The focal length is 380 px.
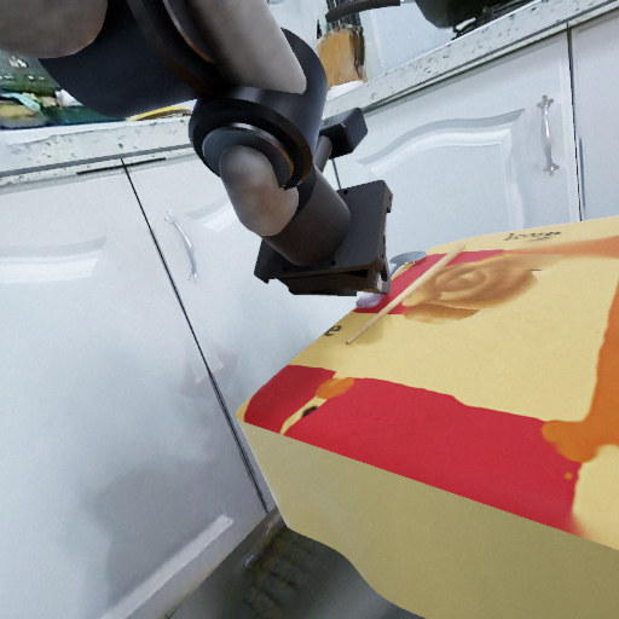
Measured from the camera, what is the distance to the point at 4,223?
453 millimetres

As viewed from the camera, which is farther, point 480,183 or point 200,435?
point 480,183

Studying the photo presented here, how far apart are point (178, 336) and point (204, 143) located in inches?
19.12

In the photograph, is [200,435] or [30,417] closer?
[30,417]

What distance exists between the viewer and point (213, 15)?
0.424 ft

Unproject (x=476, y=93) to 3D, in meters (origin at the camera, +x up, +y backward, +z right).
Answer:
(0.364, -0.644, 0.283)

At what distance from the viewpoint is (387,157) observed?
2.575ft

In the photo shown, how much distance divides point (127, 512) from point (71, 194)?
1.489ft

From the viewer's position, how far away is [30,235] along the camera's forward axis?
1.547 feet

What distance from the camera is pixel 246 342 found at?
702mm

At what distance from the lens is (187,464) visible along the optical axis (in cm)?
62.4

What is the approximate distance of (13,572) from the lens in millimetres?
464

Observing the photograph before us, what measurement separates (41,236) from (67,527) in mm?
381

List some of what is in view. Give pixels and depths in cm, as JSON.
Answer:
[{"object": "silver spoon", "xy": [404, 256], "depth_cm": 45.2}, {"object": "wooden chopstick", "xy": [460, 246], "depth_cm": 41.6}]

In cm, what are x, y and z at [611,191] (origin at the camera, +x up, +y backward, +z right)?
(18.2, -58.8, 46.5)

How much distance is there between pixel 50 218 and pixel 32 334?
14.8 centimetres

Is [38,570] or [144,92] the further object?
[38,570]

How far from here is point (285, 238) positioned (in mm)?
236
